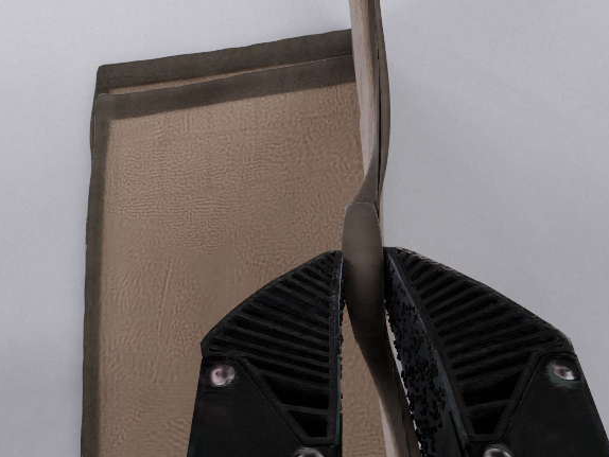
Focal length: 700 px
Point (x=438, y=132) — depth? Answer in cm. 38.3 centimeters
In this picture, how far from the camera is point (x=560, y=318)? Answer in cm. 34.5 centimeters
Need depth of point (x=545, y=9) from the camera. Answer in cm. 39.3 centimeters
Find the distance between point (x=545, y=9) and point (x=438, y=132). Answer in cm. 9.4 centimeters
